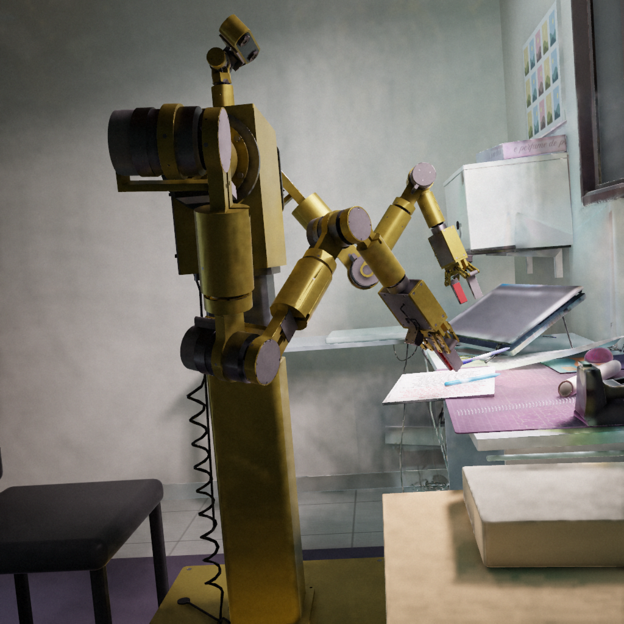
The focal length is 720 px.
> Pick the farther one: the black tape dispenser at column 590, row 406 or the laptop at column 534, row 315. Return JSON.
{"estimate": "laptop"}
> Give me the direct distance from the flat rectangular box at column 517, row 530 to the laptop at column 534, row 315. In feet, please. Return JSON.
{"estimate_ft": 3.4}
> How long would a straight line from point column 319, row 258 to the black tape dispenser at column 590, row 406 be? In feet, please. Return JSON.
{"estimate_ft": 1.6}
> Is it the flat rectangular box at column 517, row 530 or point column 519, row 345 that's closer to the camera? Return JSON.
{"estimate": "flat rectangular box at column 517, row 530"}
> depth check: point column 373, row 576 vs point column 319, row 258, which is farther
Return JSON.
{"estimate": "point column 373, row 576"}
